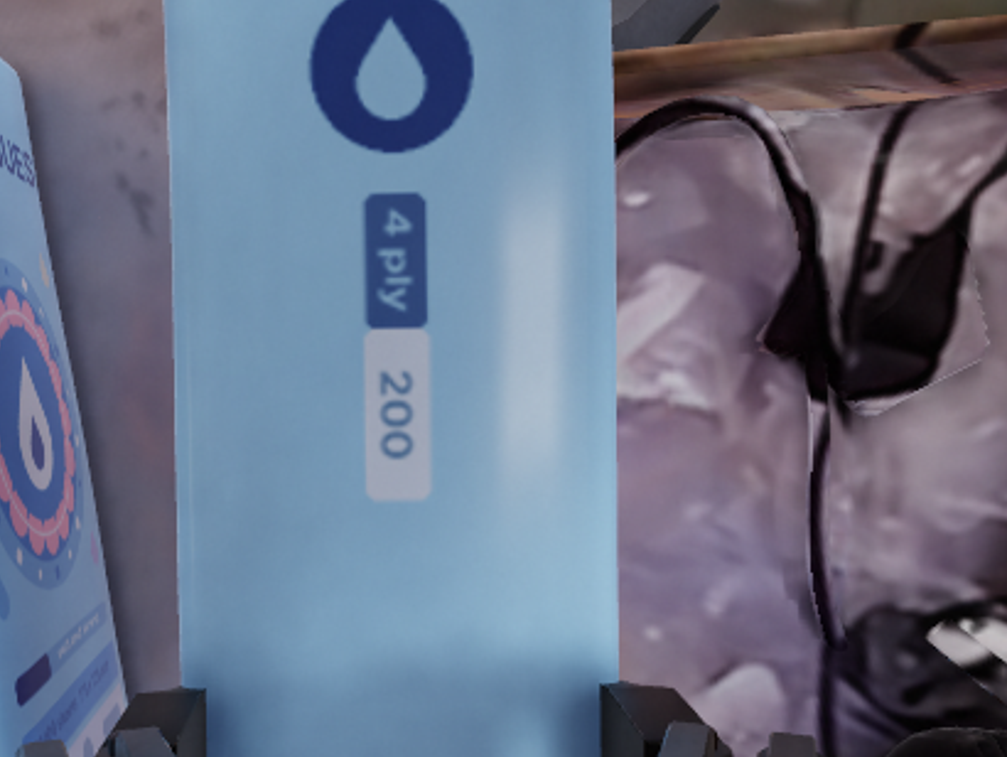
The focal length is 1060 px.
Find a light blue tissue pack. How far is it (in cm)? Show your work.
Pixel: (428, 92)
Edges: (171, 260), (616, 247)
Span in the image = sqrt((616 - 171)^2 + (260 - 247)^2) = 445 px
Actual span ≈ 8.2 cm
Distance = focal length * actual span / span in the image = 1060 * 8.2 / 445 = 19.5 cm
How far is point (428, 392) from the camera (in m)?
0.195
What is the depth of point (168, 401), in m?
0.505
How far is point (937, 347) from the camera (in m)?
0.445
